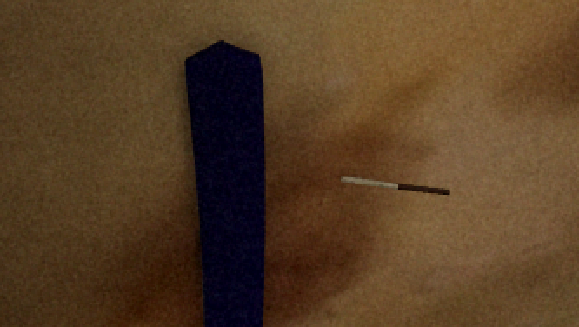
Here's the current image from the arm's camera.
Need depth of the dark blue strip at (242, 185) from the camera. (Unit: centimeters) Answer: 15.3
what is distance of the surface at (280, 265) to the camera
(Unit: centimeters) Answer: 17.5
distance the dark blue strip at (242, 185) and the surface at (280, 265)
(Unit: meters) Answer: 0.027
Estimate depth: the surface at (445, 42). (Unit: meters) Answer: 0.139
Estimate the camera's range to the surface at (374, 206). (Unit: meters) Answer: 0.164
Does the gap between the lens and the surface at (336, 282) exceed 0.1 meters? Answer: Yes
